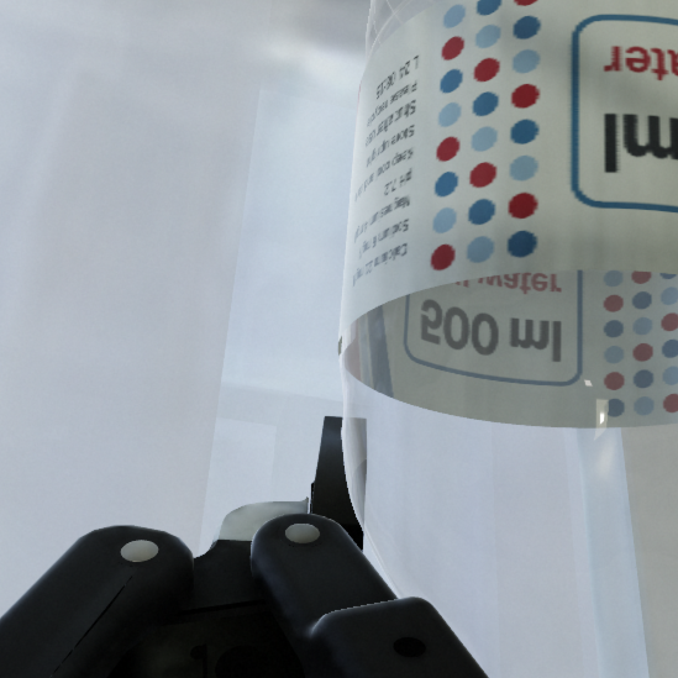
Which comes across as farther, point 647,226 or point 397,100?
point 397,100

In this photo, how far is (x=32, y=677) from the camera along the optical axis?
92 millimetres

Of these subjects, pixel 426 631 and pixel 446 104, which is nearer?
pixel 426 631

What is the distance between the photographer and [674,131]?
0.110m

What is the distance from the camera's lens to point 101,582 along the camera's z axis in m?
0.108

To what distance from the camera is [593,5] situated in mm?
115

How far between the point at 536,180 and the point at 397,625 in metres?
0.049

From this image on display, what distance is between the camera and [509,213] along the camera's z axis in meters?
0.110

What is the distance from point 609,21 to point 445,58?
20 millimetres

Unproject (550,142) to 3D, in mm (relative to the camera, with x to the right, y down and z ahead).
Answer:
(23, -22, 111)

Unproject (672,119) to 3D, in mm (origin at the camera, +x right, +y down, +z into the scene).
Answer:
(36, -24, 110)

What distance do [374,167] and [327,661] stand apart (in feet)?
0.205

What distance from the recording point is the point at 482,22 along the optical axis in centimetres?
12.0

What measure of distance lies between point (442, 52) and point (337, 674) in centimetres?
7.3

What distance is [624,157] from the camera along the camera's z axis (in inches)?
4.27

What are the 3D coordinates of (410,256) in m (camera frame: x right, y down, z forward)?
(0.008, -0.010, 0.116)

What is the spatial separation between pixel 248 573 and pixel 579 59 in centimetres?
7.1

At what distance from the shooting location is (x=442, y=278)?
11.2 centimetres

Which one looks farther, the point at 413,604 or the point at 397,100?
the point at 397,100

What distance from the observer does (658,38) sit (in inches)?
4.47
